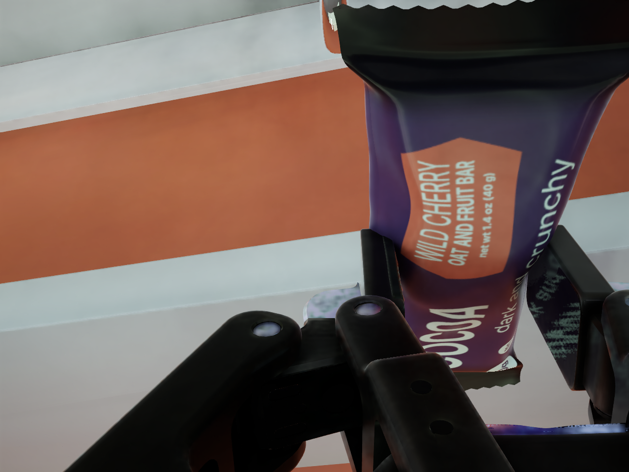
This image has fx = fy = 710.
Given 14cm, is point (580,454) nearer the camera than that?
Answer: yes
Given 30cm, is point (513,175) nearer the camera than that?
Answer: yes
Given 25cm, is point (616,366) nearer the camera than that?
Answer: yes
